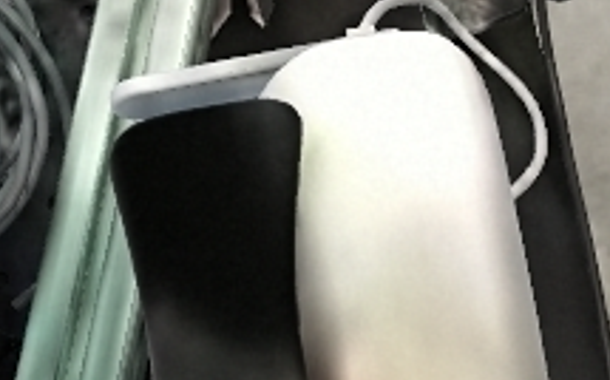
(1) distance camera the spot at x=333, y=157
1. 82.0 cm
2. 49.6 cm
Solution: 2.
(2) Say which is more distant from the camera: the spot at x=421, y=95 or the spot at x=566, y=233.
1. the spot at x=421, y=95
2. the spot at x=566, y=233
Solution: 2.
(3) Is the spot at x=282, y=182 less than 120 cm from the camera?
1. No
2. Yes
Solution: 2.
